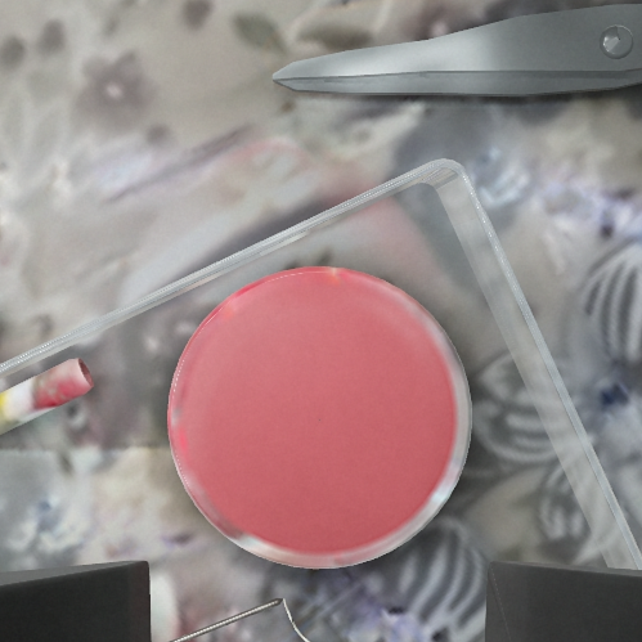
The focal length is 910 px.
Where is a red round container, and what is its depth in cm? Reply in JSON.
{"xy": [377, 409], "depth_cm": 14.1}
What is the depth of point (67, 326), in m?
0.148
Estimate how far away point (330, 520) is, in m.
0.142
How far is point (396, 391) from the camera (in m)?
0.141
